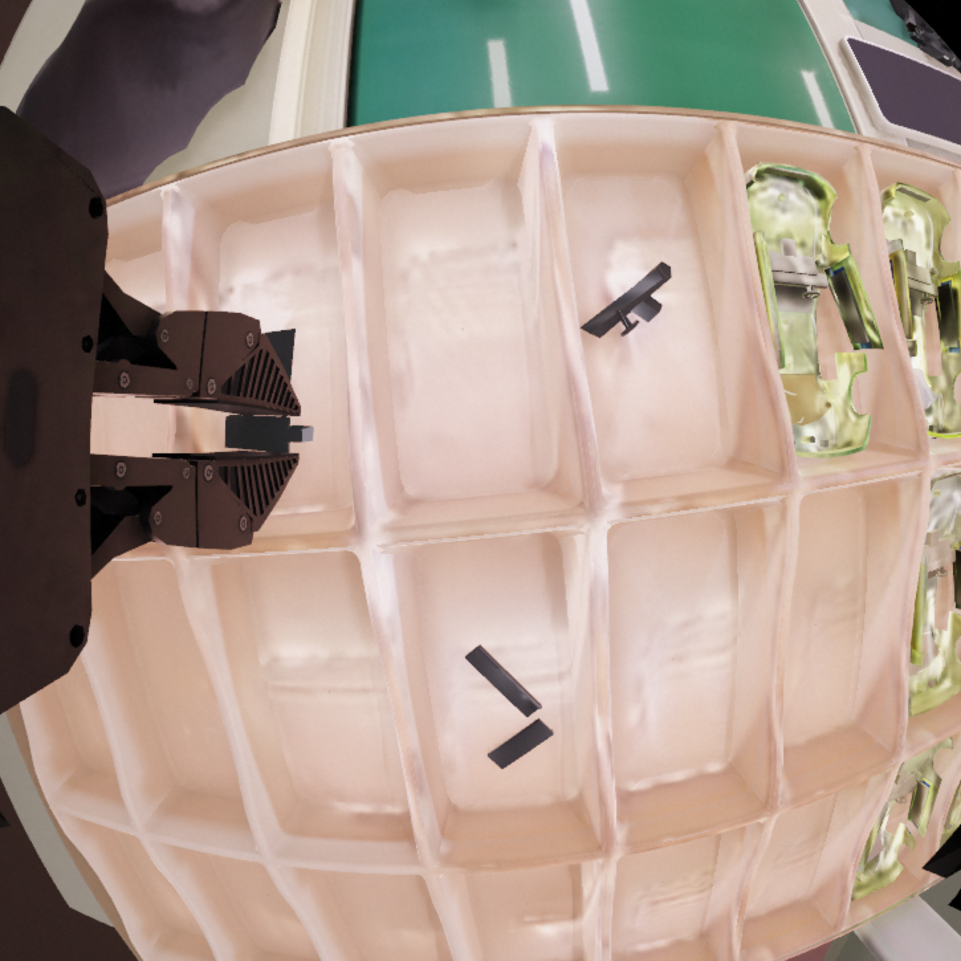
### The black rectangular bar at (495, 670): left or right of the hand? Tell me briefly.
From what I can see, right.

### In the wrist camera, up or down from the end effector centerline, how far is the black rectangular bar at (495, 670)? Answer in a sentence.
That's 10.2cm down, gripper frame.

### If we only count the gripper's forward direction, how far is the black rectangular bar at (495, 670) from the fingertips? Tell me briefly.
1.2cm or so.

